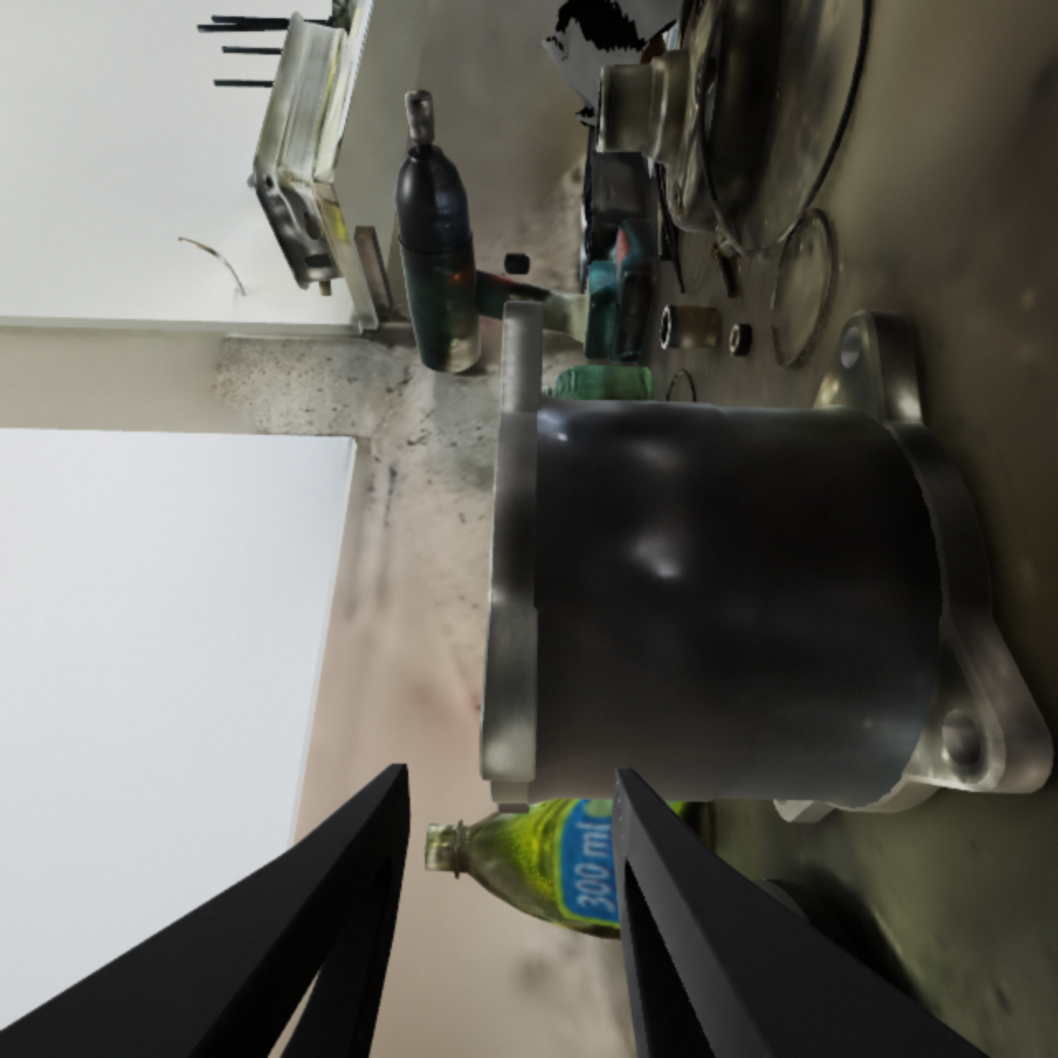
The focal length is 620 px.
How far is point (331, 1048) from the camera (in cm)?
8.1
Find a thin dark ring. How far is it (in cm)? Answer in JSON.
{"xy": [822, 309], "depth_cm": 21.3}
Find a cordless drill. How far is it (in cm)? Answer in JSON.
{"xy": [450, 285], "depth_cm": 52.1}
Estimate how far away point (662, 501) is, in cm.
14.0
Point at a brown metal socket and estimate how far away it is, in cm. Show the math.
Location: (690, 321)
Edge pixels: (661, 327), (719, 327)
Size in the image = 719 - 661 = 58 px
Real size ≈ 3.3 cm
Depth = focal length · real size / size in the image = 620 · 3.3 / 58 = 35.3 cm
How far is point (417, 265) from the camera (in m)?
0.508
